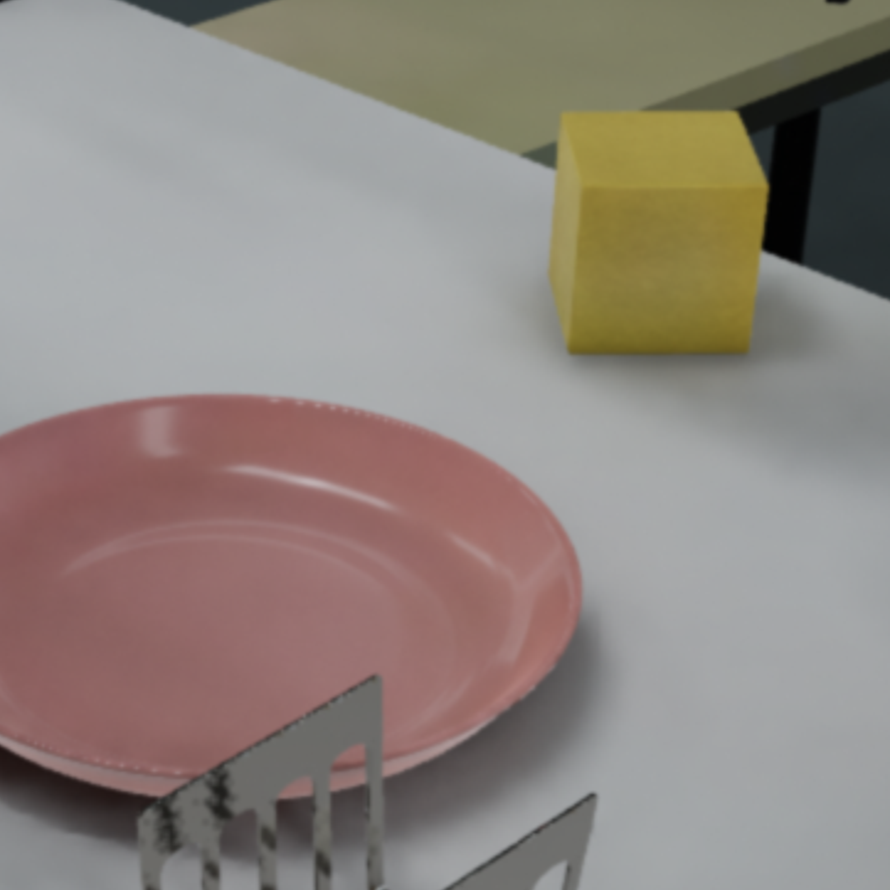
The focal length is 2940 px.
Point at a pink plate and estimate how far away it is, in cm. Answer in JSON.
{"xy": [60, 607], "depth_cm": 84.1}
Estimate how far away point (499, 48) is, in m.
1.39
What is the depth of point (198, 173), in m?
1.10
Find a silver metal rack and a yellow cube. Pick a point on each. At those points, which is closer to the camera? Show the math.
Silver metal rack: at (228, 787), depth ~ 67.7 cm
Yellow cube: at (666, 242), depth ~ 95.1 cm
Compare the depths: 67.7 < 95.1
Closer to the camera: silver metal rack
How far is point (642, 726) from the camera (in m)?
0.80
